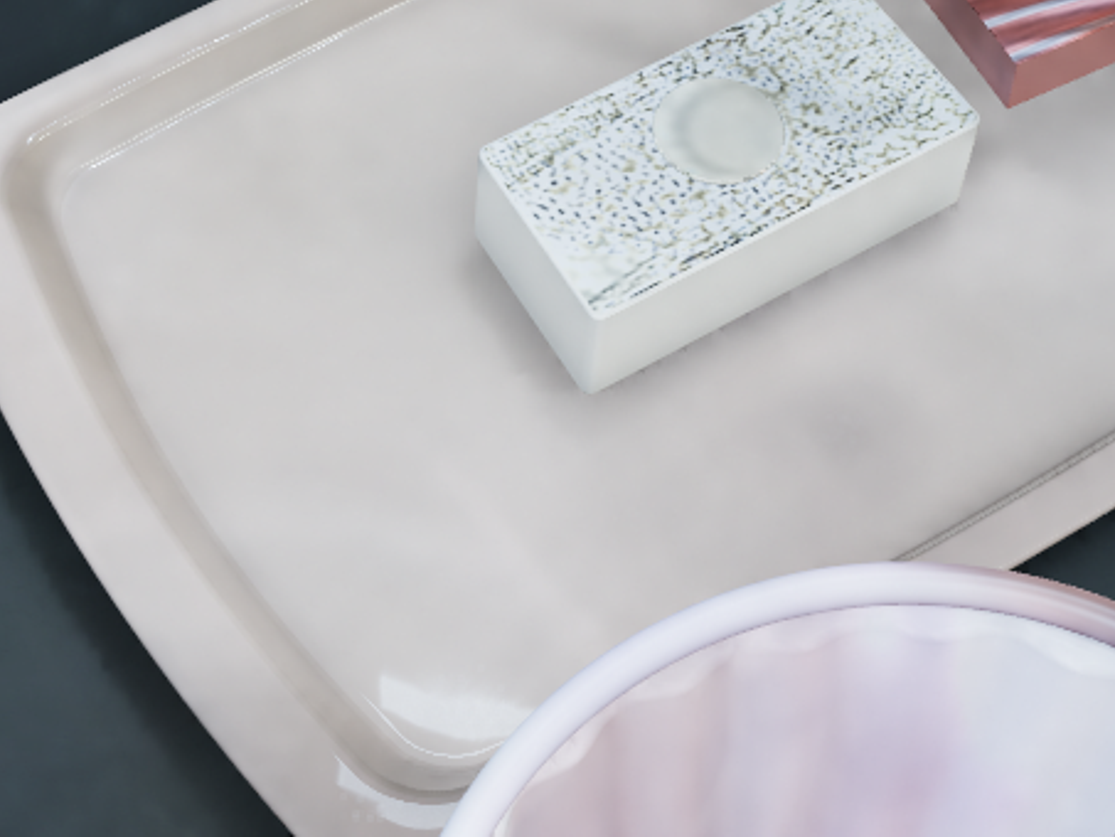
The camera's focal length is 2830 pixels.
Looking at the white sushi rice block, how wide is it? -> My estimate is 41 mm.
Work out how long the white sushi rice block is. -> Maybe 75 mm.
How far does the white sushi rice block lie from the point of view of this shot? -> Depth: 439 mm.
